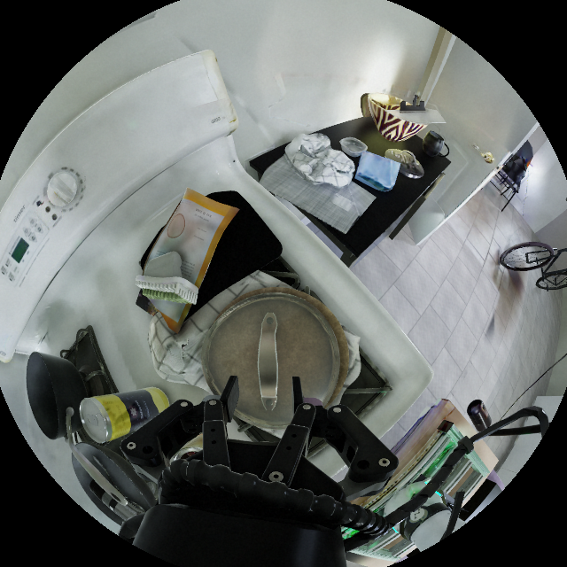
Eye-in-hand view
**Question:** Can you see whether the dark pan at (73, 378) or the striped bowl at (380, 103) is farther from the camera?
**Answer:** The striped bowl.

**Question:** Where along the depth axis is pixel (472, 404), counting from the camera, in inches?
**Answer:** Around 16 inches.

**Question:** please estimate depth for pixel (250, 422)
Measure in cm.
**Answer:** Around 20 centimetres.

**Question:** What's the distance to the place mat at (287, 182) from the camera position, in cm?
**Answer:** Around 57 centimetres.

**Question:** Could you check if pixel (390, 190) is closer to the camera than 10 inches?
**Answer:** No.

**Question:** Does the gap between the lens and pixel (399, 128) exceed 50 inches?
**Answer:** No.

